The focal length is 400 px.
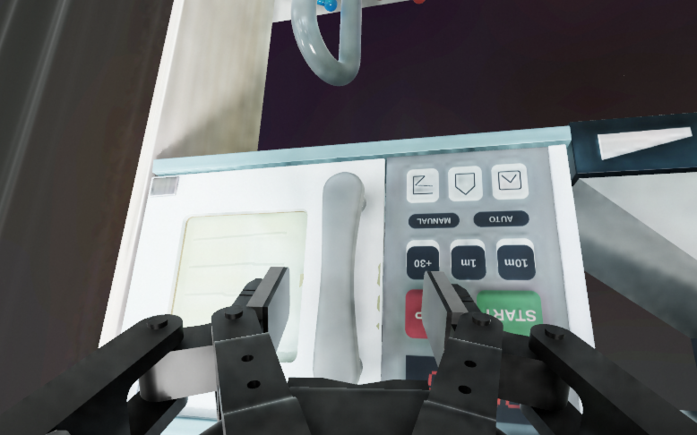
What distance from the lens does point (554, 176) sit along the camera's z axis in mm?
183

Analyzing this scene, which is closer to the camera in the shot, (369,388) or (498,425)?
(369,388)

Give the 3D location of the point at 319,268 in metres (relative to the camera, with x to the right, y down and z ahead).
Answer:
(-0.014, 0.026, 0.202)

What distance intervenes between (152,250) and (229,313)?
0.146 meters

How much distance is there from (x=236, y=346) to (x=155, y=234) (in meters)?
0.172

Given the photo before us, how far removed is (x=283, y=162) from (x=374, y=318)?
0.327ft

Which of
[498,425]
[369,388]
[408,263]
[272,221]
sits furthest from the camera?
[272,221]

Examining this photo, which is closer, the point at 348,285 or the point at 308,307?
the point at 348,285

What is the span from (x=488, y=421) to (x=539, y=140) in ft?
0.524

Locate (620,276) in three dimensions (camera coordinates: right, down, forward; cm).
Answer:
(17.1, 3.7, 24.3)

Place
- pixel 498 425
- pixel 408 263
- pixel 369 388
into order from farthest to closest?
pixel 408 263, pixel 498 425, pixel 369 388

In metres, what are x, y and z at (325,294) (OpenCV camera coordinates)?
(-0.009, 0.032, 0.167)

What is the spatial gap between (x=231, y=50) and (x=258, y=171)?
17.1 centimetres

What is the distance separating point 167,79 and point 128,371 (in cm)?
23.0

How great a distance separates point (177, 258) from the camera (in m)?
0.228

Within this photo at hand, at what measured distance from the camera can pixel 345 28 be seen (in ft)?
1.049

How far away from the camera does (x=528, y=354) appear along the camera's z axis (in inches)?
4.13

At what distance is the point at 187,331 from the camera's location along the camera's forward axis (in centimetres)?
11.3

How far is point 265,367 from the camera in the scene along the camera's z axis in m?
0.081

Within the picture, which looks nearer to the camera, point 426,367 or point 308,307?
point 426,367

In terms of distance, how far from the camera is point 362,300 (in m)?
0.192

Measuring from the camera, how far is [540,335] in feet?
0.345

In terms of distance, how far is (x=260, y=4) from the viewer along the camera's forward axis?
0.397 meters
